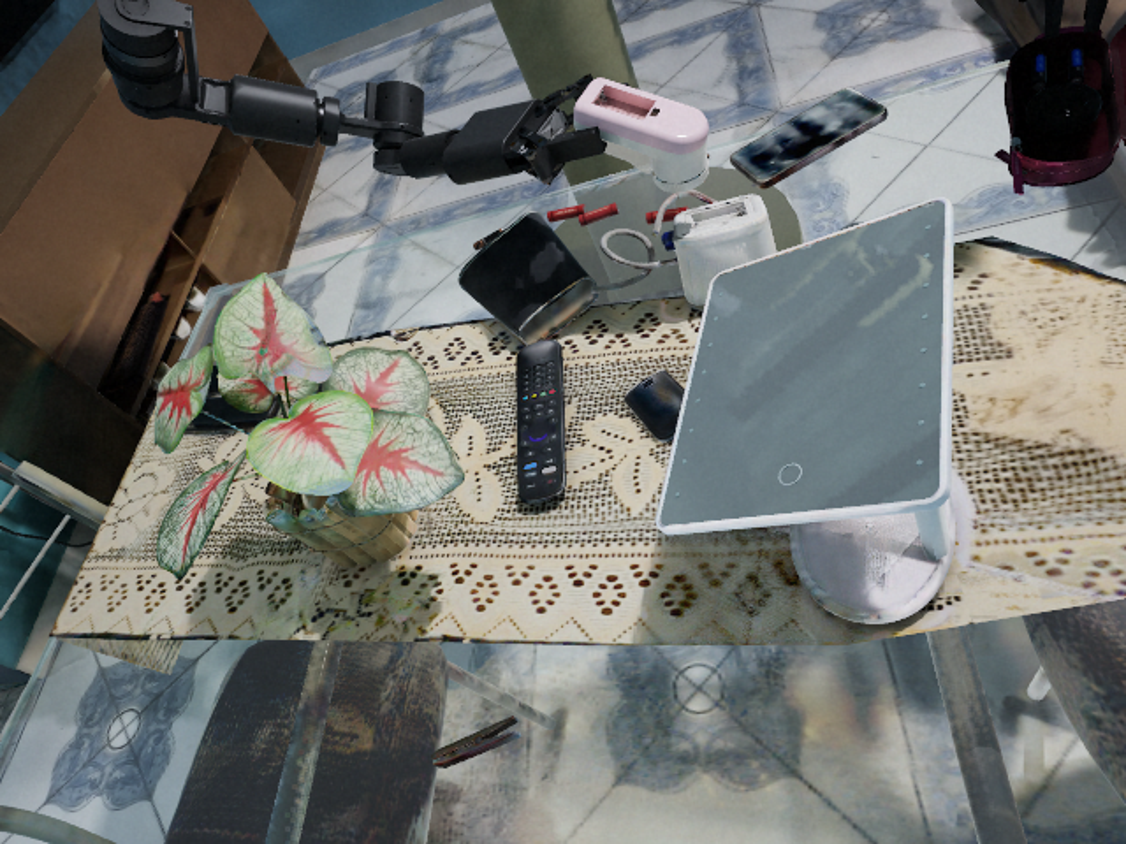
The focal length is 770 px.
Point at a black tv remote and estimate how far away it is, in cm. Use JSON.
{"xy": [546, 378], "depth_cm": 79.5}
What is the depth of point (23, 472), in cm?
94.2
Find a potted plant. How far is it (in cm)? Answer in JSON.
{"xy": [373, 454], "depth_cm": 62.9}
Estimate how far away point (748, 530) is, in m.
0.635
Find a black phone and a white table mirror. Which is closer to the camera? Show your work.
Black phone: pixel (831, 127), depth ~ 88.1 cm
White table mirror: pixel (822, 357), depth ~ 46.1 cm
Comparison: 46.1 < 88.1
Closer: white table mirror
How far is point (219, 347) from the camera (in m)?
0.595
